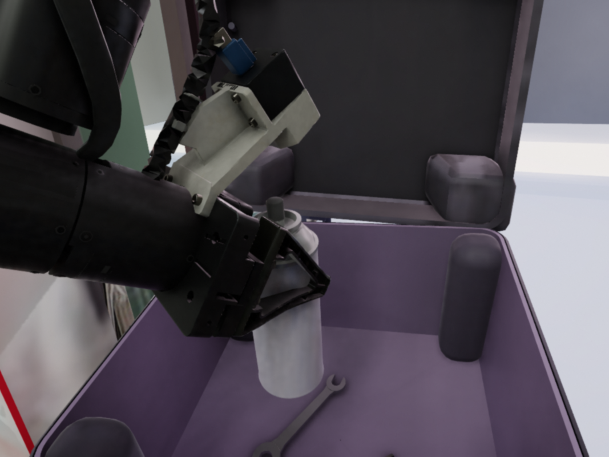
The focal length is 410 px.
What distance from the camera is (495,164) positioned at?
529mm

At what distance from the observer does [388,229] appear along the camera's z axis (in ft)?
1.770

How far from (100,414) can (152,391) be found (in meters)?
0.081

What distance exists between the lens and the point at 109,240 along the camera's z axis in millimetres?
174

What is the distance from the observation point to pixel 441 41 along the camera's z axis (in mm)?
514

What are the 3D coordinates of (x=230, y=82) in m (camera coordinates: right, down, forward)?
(-0.039, -0.076, 0.214)

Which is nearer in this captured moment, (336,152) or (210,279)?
(210,279)

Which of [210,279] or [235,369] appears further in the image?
[235,369]

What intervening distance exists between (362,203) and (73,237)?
1.530 feet

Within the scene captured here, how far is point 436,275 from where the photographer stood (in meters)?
0.562

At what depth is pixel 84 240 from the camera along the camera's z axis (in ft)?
0.551

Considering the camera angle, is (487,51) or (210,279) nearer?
(210,279)

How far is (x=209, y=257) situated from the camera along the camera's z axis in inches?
7.61

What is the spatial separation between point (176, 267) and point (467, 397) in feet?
1.543

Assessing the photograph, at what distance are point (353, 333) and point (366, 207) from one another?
204 mm

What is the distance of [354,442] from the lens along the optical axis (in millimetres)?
487

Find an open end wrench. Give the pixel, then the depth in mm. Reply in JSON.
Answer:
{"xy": [329, 391], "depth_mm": 543}

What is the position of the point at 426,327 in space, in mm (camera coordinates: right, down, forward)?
(185, 149, 616)
